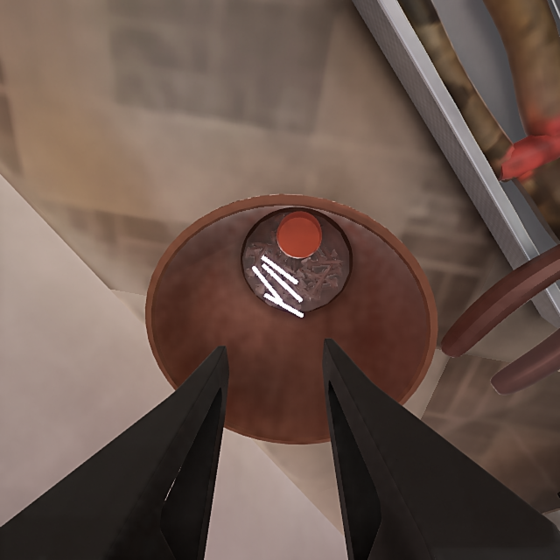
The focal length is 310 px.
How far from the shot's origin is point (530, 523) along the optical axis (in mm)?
42

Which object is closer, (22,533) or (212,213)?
(22,533)

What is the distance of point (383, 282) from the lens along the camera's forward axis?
6.48 inches

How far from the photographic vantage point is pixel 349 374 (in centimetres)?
8.4

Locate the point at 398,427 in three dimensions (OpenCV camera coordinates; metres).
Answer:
(0.024, 0.030, 0.062)

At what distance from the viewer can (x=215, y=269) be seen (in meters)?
0.187

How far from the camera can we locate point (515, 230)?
17.2cm

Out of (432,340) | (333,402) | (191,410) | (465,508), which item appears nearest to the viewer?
(465,508)

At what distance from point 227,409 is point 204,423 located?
0.212ft

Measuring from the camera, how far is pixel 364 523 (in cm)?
8.2

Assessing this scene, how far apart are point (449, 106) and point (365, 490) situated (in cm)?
17.0

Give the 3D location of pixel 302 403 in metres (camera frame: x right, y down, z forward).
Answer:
(0.013, 0.070, 0.173)

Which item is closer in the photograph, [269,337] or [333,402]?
[333,402]

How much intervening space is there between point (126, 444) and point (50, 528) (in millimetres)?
18

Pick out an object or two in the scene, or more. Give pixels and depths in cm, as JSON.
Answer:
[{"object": "orange cap", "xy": [291, 235], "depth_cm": 19.0}, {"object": "tin snips", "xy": [504, 292], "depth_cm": 17.1}]

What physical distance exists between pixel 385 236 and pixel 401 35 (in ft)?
0.344

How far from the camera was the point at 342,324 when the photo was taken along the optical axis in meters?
0.207

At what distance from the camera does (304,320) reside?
0.231 meters
